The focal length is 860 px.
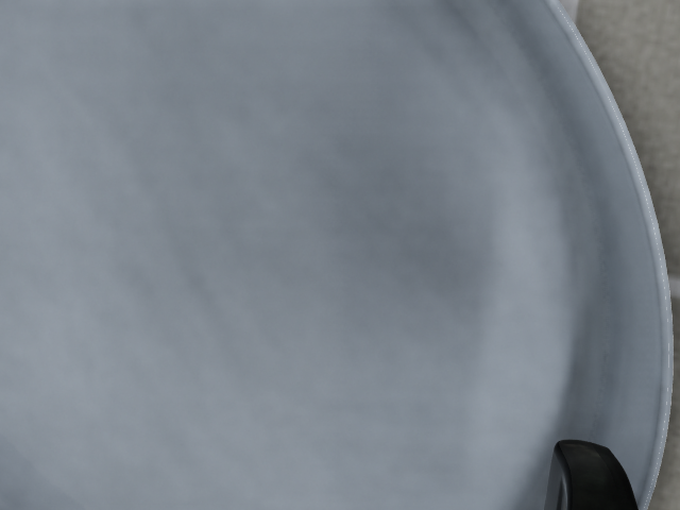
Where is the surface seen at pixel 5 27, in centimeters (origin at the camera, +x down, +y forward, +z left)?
(-4.1, 15.5, 6.0)

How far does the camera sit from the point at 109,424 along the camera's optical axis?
0.596ft

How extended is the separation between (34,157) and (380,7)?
0.245ft

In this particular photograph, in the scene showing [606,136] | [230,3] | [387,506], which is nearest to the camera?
[606,136]

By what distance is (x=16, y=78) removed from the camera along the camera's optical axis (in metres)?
0.158

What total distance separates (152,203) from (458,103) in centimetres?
6.0

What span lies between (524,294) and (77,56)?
0.088 m

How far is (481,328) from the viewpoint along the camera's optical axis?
143 mm

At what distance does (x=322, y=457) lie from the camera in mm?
165

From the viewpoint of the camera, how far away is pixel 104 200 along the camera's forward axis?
0.161 m

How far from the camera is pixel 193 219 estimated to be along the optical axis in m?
0.156

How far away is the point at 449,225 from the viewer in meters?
0.139

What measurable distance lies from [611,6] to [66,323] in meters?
0.119

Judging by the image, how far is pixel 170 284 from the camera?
0.534ft

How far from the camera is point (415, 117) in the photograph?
0.440 ft

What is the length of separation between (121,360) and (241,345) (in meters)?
0.028

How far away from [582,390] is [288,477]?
2.44 inches

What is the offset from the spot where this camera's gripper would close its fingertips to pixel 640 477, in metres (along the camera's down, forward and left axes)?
(0.000, 0.008, 0.002)

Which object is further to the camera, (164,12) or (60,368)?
(60,368)

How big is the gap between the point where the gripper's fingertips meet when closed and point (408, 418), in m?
0.051

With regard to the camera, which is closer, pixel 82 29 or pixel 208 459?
pixel 82 29

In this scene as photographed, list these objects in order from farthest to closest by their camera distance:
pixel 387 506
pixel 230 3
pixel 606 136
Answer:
1. pixel 387 506
2. pixel 230 3
3. pixel 606 136

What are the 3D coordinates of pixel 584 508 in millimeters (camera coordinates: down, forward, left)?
(27, 92, -27)

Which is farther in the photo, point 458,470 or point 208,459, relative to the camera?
point 208,459

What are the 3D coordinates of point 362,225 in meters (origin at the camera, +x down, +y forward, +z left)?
(-0.005, 0.144, -0.004)
